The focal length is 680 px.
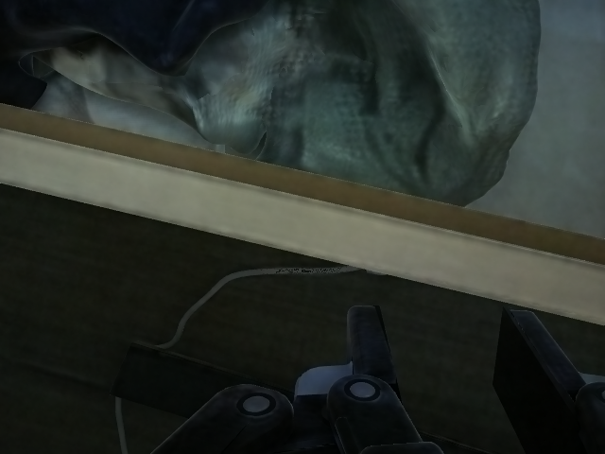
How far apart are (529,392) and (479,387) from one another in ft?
2.669

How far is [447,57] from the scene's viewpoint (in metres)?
0.274

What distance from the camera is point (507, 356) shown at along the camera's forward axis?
0.159 m

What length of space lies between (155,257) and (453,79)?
0.743m

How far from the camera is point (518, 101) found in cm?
27.9

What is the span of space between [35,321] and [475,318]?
61.7 cm

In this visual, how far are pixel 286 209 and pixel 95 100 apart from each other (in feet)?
0.544

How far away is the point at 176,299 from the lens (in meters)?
0.956

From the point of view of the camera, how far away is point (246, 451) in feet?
0.344

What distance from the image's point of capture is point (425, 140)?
31.9 cm

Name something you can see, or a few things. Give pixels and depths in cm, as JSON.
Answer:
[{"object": "white power cable", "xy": [208, 294], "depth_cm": 94.7}]

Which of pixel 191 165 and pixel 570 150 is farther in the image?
pixel 570 150

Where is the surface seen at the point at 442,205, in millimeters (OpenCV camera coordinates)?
(56, -8, 272)

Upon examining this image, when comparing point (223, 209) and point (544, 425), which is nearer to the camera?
point (544, 425)

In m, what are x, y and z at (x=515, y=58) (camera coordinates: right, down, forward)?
(0.085, -0.067, 0.271)

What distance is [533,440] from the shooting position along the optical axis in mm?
139

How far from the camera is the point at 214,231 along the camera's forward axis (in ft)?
0.763

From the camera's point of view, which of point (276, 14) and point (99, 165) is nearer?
point (99, 165)
